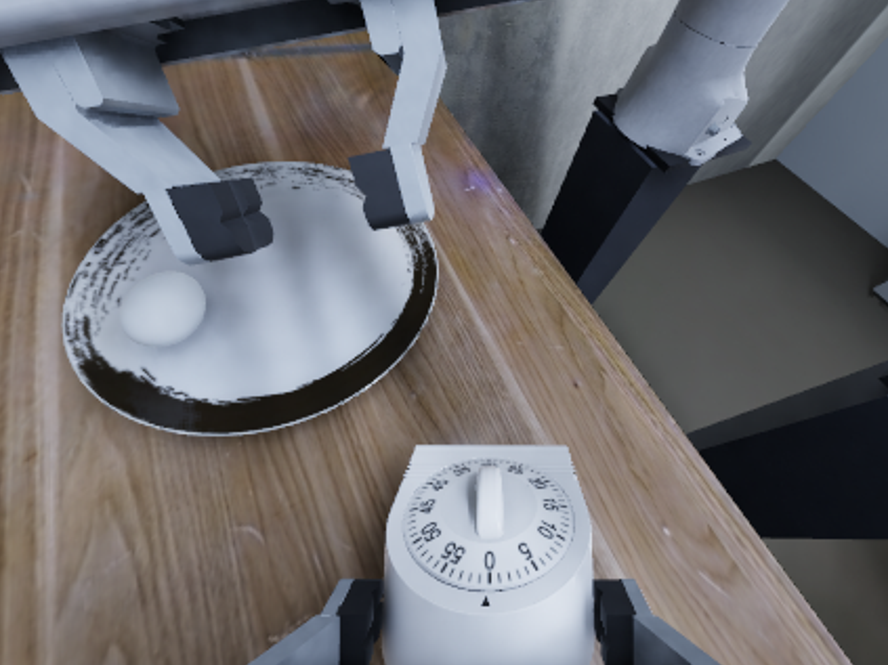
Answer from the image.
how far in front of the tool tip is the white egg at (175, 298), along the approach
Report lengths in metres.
0.111
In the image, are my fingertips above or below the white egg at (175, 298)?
below
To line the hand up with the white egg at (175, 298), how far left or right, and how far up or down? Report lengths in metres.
0.212 left; 0.105 up
